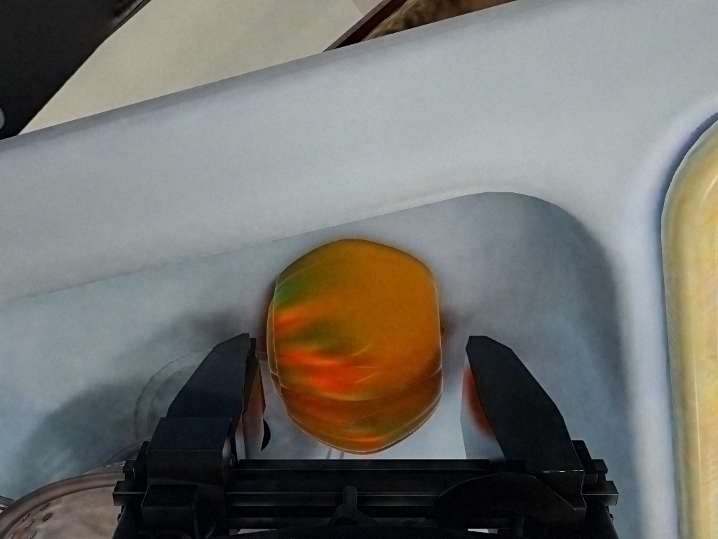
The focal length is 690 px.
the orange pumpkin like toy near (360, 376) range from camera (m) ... 0.17
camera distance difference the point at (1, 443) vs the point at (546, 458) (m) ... 0.08
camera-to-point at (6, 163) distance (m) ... 0.11
